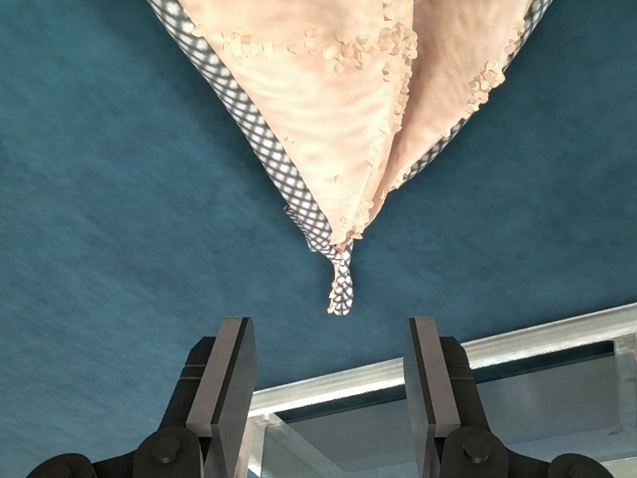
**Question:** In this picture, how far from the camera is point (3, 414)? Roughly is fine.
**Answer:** 30 cm.

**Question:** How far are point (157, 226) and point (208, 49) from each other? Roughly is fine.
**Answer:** 9 cm.

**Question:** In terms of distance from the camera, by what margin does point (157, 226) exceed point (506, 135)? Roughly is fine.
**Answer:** 3 cm.

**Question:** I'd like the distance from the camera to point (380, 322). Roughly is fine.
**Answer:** 22 cm.

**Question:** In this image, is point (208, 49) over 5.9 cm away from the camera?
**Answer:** Yes.

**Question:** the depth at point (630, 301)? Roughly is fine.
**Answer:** 20 cm.

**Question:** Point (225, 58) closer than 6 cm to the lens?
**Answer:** No.

